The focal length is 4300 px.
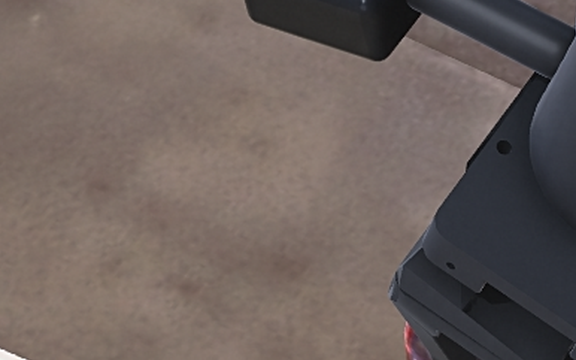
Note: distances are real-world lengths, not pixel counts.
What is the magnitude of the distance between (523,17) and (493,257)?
5.9cm

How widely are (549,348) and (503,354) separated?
0.011 metres

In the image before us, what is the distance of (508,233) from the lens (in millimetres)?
1041

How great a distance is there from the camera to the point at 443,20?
105.1 cm

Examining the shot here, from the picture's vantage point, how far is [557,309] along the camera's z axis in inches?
40.70

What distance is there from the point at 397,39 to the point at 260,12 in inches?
1.43

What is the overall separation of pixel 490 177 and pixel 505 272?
0.026m

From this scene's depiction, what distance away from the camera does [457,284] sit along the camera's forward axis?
1052 mm

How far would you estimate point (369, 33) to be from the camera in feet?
3.439

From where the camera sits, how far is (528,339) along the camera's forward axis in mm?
1054

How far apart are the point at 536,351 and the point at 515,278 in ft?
0.086

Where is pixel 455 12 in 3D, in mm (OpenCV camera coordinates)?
(41, -41, 1048)

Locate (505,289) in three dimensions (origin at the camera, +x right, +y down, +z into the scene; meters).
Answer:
(0.052, 0.026, 1.038)

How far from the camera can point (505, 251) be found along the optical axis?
1.038m

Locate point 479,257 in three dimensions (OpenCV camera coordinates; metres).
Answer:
(0.046, 0.019, 1.036)

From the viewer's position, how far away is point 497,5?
1.045 metres

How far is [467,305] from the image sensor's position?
105.4 cm
